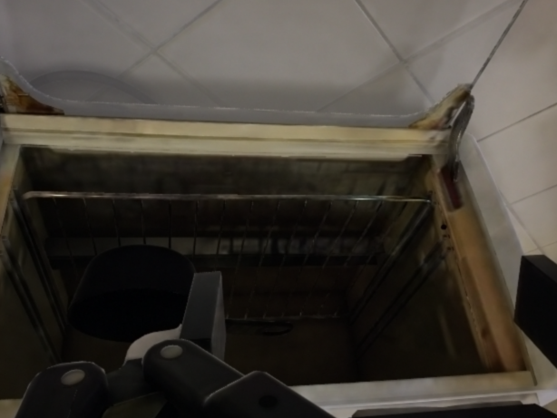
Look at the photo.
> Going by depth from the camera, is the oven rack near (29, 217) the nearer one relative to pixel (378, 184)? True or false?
true
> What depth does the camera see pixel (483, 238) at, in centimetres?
about 33.6 centimetres
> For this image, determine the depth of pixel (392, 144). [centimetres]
about 36.5 centimetres
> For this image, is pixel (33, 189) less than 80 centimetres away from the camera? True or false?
true
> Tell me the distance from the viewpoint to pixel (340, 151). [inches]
about 14.3 inches
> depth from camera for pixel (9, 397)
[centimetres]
about 31.3 centimetres
